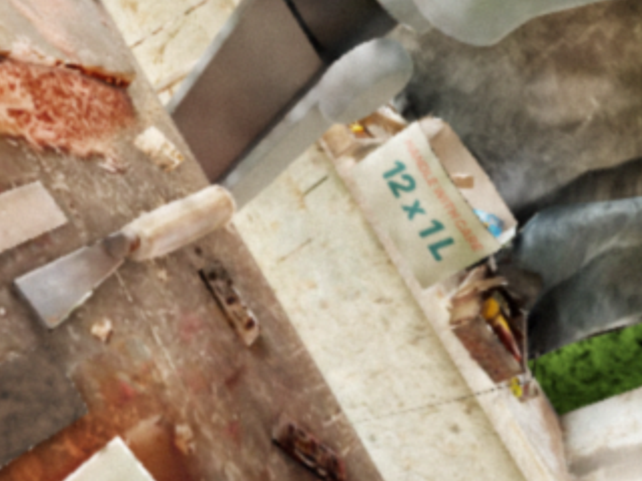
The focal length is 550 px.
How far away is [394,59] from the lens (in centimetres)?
72.8

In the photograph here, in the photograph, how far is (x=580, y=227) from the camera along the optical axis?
147.8 centimetres

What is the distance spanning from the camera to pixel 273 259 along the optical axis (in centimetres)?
181.8

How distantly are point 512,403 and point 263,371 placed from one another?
3.778ft

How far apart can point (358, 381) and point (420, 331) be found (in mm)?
276

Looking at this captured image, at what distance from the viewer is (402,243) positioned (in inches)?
55.21

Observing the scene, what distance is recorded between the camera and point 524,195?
1569 millimetres

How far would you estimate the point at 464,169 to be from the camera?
5.367 ft

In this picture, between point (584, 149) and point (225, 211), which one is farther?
point (584, 149)

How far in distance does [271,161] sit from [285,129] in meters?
0.09

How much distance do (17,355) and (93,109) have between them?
0.825 feet

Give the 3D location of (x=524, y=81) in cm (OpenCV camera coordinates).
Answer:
(51.3, -40.7, 144.7)

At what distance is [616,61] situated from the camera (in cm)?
131.6

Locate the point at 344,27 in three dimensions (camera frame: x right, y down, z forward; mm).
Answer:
(26, -283, 733)

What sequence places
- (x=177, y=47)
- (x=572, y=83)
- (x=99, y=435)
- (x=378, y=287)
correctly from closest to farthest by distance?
(x=99, y=435)
(x=572, y=83)
(x=378, y=287)
(x=177, y=47)

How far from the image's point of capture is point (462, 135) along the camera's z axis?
5.357 ft

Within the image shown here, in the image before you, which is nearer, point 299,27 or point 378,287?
point 299,27
